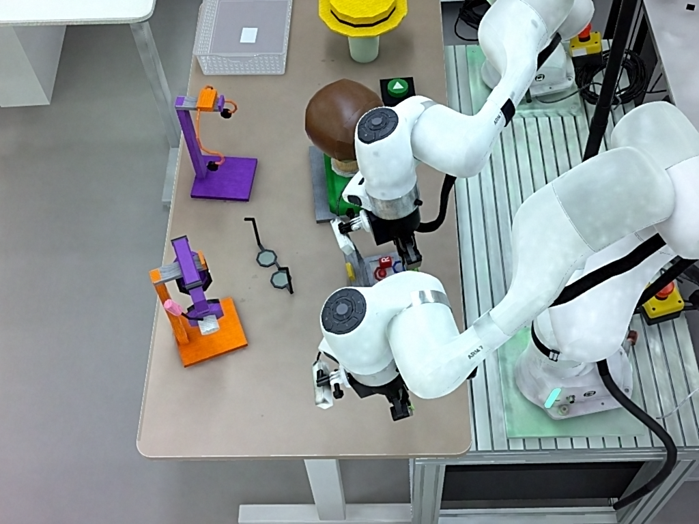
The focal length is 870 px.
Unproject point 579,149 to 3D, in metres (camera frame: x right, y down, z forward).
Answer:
(0.547, -0.266, 2.068)

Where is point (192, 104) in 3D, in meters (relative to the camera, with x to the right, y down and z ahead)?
(-0.301, -0.302, 1.675)

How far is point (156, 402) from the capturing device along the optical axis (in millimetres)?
1603

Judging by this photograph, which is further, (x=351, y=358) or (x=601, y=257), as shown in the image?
(x=601, y=257)

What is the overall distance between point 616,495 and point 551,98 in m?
1.00

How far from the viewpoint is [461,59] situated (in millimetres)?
2241

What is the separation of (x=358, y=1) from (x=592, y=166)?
97.9cm

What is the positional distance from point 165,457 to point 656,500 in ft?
3.62

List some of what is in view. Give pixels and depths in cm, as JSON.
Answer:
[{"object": "headset", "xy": [209, 312], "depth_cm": 149.4}, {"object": "neckband", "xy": [203, 103], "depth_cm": 165.8}, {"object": "spectacles", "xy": [276, 279], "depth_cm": 173.1}]

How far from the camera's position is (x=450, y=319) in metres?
1.19

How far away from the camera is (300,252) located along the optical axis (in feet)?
5.80

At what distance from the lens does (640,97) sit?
9.040 feet

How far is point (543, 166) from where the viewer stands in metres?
2.04

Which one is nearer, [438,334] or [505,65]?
[438,334]

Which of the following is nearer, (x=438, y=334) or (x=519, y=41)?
(x=438, y=334)

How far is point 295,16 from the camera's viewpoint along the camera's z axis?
214.7 centimetres

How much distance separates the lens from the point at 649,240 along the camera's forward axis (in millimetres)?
1168

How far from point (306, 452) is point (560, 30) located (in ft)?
2.90
